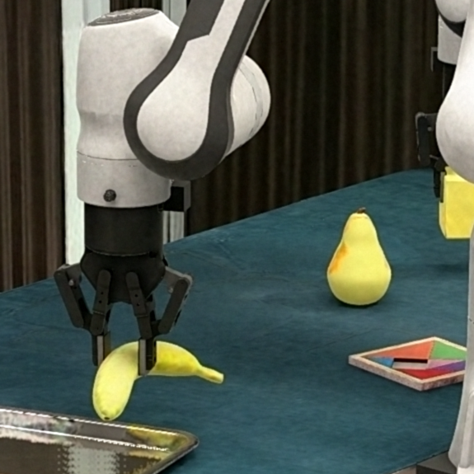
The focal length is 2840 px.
From the image, the width of the yellow pear at (368, 269) is estimated at 0.2 ft.
The distance from the camera to the silver metal tray at (57, 444) comes out to 8.9 ft.
Comparing how far the yellow pear at (368, 269) and the yellow banana at (115, 382) are from the camera, the farther is the yellow pear.
